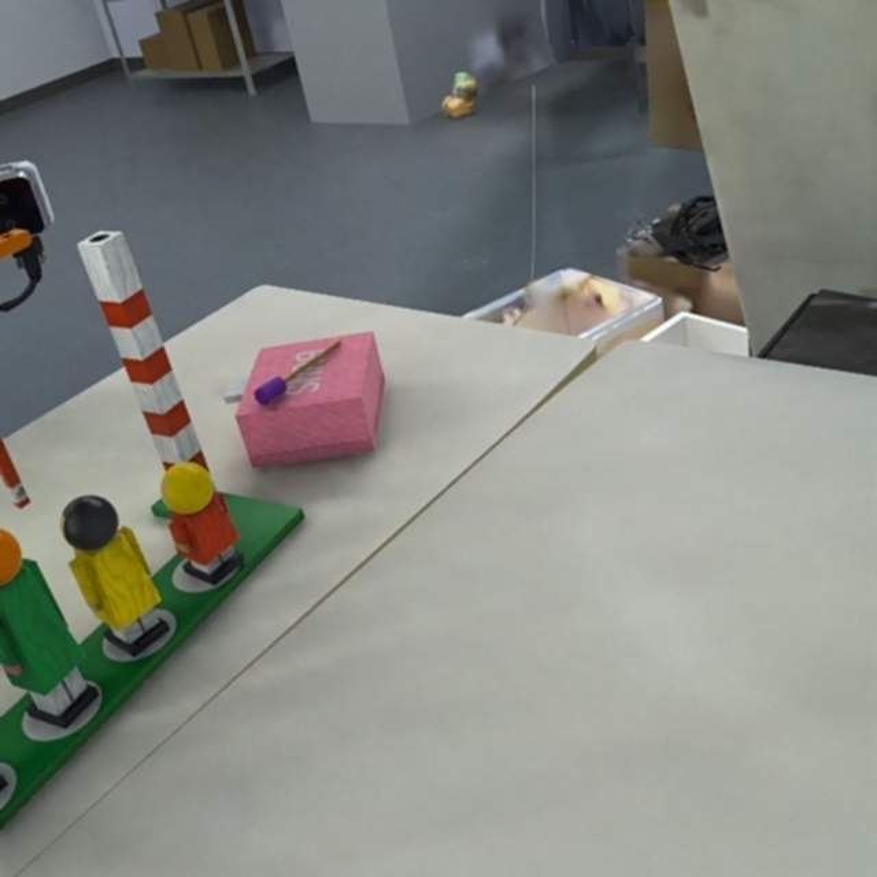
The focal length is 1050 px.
Q1. is the yellow doll located at (115, 552) over 3in wide
Write 1 for yes and 0 for no.
A1. 0

Q2. How wide is the red doll located at (210, 543), for grasping purposes?
A2. 1.6in.

Q3. Which of the purple tipped stick or the red doll located at (210, 543) is the shorter distance from the camera?
A3. The red doll.

Q4. From where this photo was taken, how far away is the yellow doll located at (115, 552)?
A4. 22.9in.

Q5. which is deeper the green doll located at (41, 646) or the red hanger
A5. The red hanger.

